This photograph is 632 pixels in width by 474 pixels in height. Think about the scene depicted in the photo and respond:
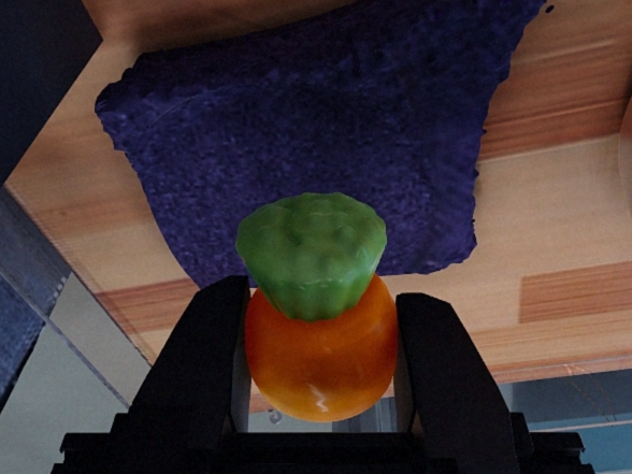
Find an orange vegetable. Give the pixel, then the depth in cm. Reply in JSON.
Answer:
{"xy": [326, 322], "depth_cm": 10.6}

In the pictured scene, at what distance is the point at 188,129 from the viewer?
14.0 cm

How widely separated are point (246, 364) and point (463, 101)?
84 mm

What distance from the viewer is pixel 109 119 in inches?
4.95

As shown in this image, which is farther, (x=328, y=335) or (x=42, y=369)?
(x=42, y=369)

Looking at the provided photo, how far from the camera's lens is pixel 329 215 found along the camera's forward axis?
0.342 ft

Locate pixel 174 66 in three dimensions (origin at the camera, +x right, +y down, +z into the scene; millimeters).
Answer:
(-35, -43, 130)

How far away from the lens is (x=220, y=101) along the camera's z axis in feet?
0.438

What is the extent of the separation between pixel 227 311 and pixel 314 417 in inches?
1.21

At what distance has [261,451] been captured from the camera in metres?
0.098

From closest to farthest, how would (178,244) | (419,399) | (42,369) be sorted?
(419,399) → (178,244) → (42,369)

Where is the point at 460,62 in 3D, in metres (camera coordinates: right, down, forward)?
(0.033, -0.040, 0.117)

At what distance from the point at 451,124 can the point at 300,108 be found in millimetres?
40

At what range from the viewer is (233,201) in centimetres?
15.6

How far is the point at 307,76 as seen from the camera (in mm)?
116

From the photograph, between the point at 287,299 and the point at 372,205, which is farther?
the point at 372,205

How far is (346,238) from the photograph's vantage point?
9.9cm

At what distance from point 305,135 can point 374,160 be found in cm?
2.1
